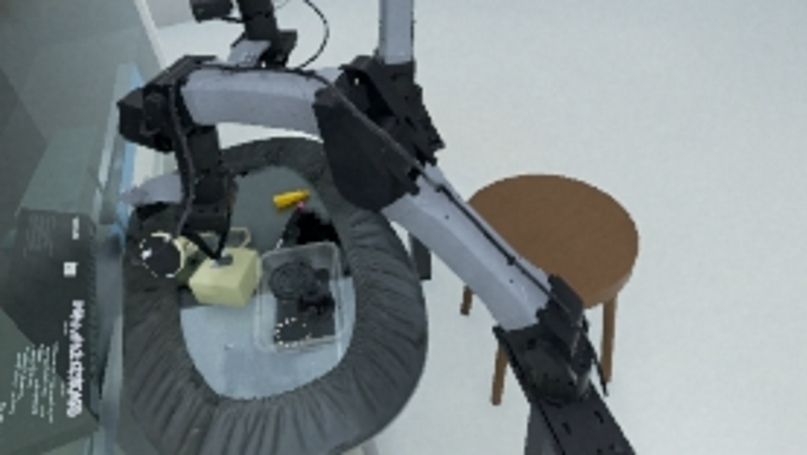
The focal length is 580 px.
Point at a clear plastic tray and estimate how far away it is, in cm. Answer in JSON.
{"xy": [263, 313], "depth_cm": 83.5}
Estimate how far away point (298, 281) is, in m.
0.875
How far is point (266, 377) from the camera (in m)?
0.784
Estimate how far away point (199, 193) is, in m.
0.729
